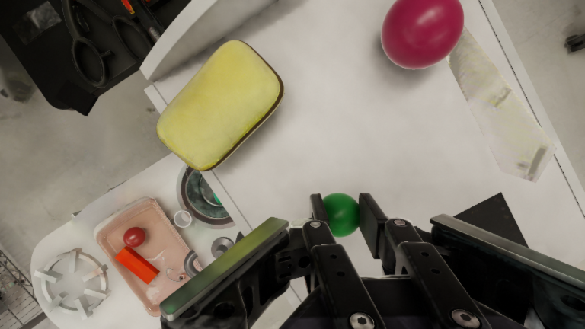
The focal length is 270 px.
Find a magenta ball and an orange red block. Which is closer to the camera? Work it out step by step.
Magenta ball: pixel (432, 40), depth ≈ 16.4 cm
Orange red block: pixel (136, 263), depth ≈ 55.6 cm
Depths: 16.4 < 55.6
Closer: magenta ball
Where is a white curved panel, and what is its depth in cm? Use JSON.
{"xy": [162, 60], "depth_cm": 18.9}
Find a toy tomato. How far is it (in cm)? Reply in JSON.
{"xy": [137, 233], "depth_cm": 53.4}
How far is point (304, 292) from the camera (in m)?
0.225
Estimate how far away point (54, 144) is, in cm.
105.3
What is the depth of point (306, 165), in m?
0.216
